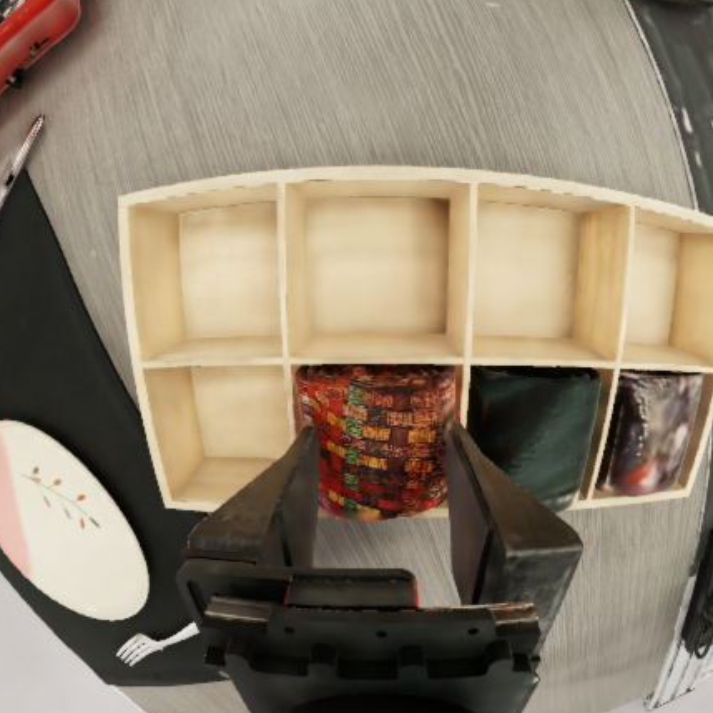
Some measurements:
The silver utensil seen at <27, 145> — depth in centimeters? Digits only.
19.8
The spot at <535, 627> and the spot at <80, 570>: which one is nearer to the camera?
spot at <535, 627>
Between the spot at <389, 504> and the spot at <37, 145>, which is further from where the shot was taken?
spot at <37, 145>
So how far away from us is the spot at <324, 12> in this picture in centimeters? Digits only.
18.1
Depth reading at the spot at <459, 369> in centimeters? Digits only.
18.0
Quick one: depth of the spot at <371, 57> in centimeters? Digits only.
18.8
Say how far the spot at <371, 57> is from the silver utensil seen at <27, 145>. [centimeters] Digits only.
23.3
